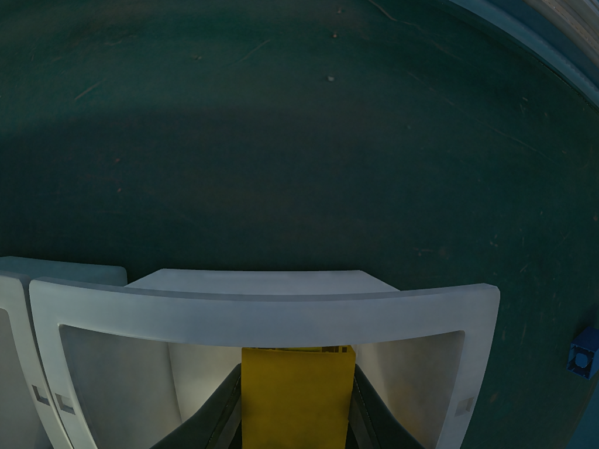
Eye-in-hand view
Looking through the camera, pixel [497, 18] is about 15.9 cm away.
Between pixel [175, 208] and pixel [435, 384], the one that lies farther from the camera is pixel [175, 208].
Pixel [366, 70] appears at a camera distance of 13.5 cm.
